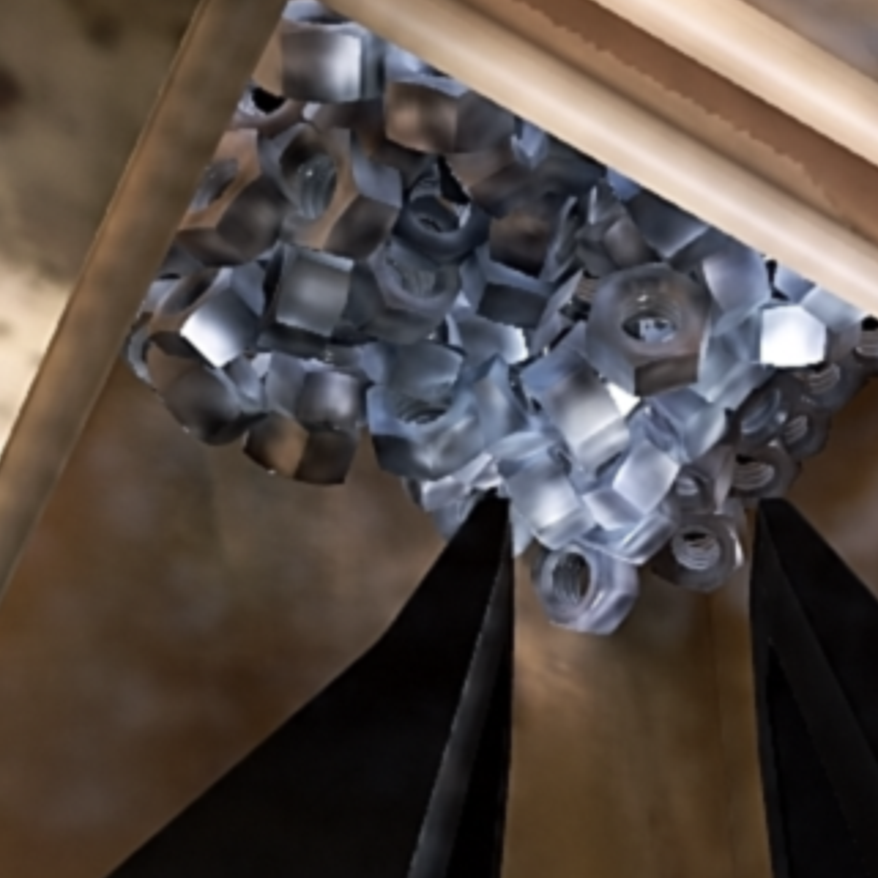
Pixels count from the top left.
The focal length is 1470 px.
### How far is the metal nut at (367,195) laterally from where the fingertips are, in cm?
3.0 to the left

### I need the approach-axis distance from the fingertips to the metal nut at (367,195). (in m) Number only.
0.038

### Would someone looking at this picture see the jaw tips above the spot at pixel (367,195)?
no

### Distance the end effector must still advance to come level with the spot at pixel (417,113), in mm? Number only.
38

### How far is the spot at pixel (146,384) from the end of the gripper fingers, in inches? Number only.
3.6

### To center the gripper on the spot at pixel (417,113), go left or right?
left

